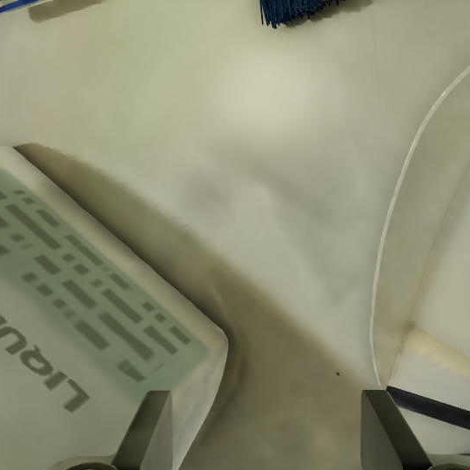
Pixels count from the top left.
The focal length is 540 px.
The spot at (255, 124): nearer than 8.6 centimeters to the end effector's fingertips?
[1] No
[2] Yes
1
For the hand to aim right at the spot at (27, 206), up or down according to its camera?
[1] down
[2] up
2
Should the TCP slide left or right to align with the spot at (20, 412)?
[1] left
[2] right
1
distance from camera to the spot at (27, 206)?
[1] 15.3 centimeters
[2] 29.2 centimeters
2
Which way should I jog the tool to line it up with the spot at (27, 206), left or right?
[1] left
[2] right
1
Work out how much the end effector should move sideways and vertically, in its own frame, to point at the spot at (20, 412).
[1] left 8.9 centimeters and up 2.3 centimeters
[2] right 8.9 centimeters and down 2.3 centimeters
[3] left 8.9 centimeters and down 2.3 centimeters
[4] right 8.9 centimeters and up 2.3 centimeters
3
